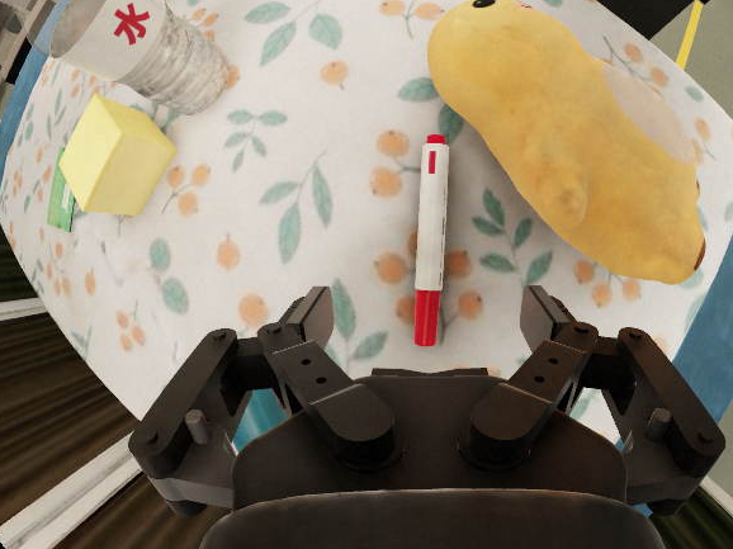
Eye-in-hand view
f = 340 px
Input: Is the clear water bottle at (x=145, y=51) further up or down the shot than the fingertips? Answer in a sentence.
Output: The clear water bottle at (x=145, y=51) is further up in the shot.
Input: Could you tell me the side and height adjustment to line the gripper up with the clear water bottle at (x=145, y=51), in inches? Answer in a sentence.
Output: Before approaching the clear water bottle at (x=145, y=51), the arm must first move 6.5 inches left and 5.6 inches up.
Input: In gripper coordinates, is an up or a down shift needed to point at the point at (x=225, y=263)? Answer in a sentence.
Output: For pointing at the point at (x=225, y=263), the required vertical shift in gripper coordinates is down.
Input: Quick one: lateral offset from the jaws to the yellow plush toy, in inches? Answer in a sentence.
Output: To be in line with the yellow plush toy, the fingertips should slide 2.7 inches right.
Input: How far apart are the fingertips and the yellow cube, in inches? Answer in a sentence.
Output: The distance separating the yellow cube from the fingertips is 9.4 inches.
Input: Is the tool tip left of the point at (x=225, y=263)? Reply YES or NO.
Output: NO
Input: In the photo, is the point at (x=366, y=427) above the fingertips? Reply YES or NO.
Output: NO.
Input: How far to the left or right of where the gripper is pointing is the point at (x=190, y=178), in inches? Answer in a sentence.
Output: The lateral offset of the point at (x=190, y=178) from the gripper fingertips is 7.6 inches left.
